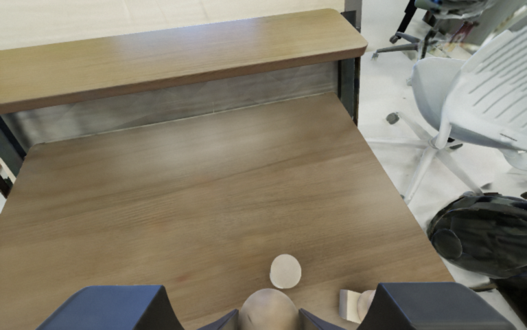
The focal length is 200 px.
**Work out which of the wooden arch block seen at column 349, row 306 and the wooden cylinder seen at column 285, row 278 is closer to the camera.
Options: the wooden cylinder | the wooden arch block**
the wooden cylinder

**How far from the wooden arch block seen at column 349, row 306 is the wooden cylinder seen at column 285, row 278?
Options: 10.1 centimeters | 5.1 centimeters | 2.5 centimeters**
10.1 centimeters

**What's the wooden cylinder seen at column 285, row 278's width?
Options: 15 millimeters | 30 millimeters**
30 millimeters

